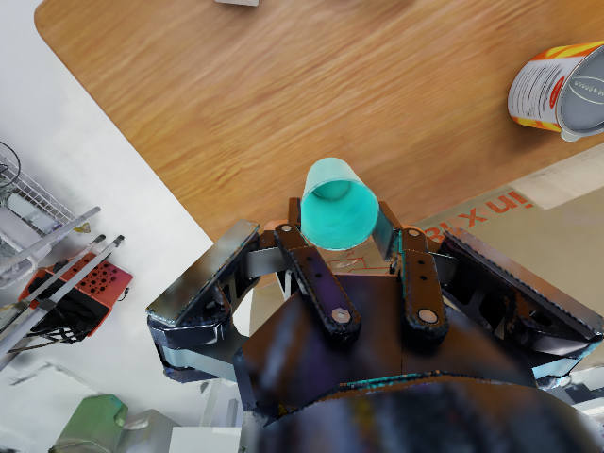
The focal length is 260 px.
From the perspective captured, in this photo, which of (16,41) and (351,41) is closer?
(351,41)

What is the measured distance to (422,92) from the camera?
0.241m

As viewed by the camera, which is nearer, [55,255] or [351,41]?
[351,41]

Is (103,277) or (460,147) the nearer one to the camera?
(460,147)

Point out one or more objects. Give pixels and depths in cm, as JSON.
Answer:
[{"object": "tin can", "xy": [555, 64], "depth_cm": 20.1}, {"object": "turquoise cup", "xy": [340, 199], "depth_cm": 21.8}]

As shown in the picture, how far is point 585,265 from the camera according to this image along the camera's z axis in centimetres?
22.5

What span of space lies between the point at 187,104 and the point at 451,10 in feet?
0.794

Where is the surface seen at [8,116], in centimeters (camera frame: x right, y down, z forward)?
(-108.7, -40.7, 95.1)

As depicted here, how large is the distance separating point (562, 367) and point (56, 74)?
1.355 metres

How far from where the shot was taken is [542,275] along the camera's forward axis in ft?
0.773

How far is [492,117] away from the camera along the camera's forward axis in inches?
9.89

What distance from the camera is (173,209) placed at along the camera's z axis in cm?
114.0

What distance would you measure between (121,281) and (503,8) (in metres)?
1.538

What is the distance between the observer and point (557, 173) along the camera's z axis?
0.956 feet

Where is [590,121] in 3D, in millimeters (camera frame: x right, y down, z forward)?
(232, -85, 207)

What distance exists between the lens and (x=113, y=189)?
3.580 ft

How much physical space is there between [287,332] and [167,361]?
1.62 inches

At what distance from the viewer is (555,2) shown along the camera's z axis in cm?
20.9
